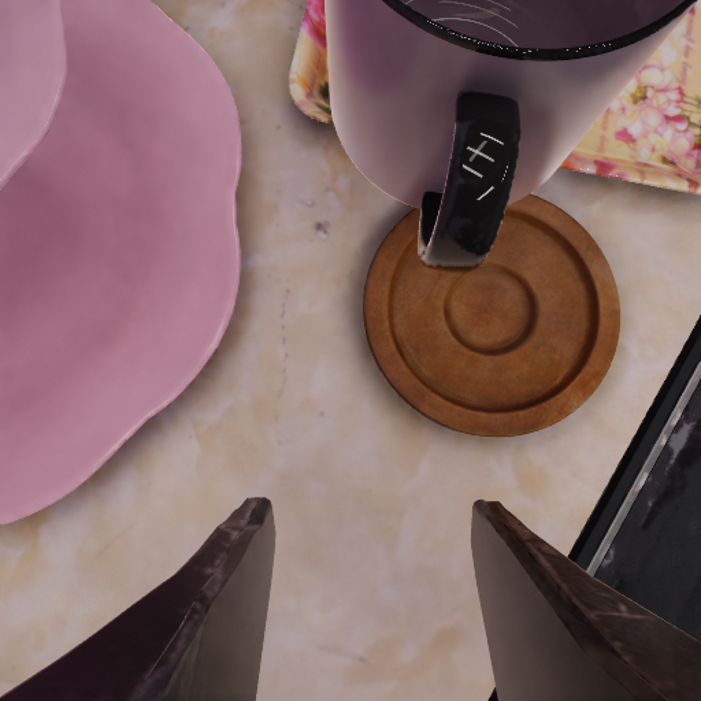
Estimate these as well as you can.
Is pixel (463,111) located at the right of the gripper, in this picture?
yes
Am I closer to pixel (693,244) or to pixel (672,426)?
pixel (672,426)
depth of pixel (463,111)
119 mm
